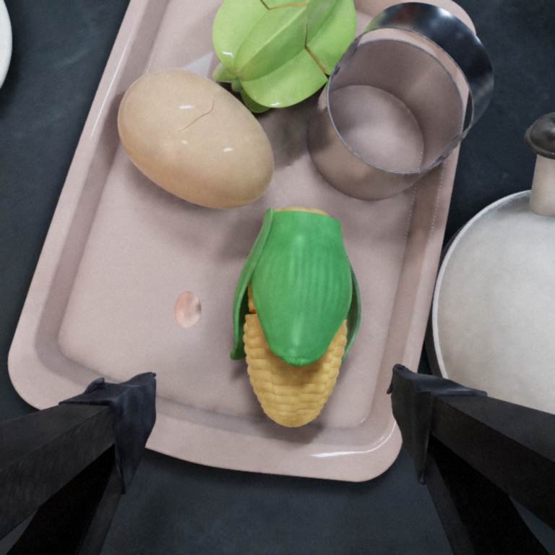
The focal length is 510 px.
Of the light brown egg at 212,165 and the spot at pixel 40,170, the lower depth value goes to the light brown egg at 212,165.
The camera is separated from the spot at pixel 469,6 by 25 centimetres.
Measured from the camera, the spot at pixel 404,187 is 21 centimetres away.
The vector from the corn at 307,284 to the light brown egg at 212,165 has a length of 5 centimetres.
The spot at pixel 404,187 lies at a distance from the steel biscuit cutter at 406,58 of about 5 centimetres.
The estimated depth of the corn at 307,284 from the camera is 16 centimetres.
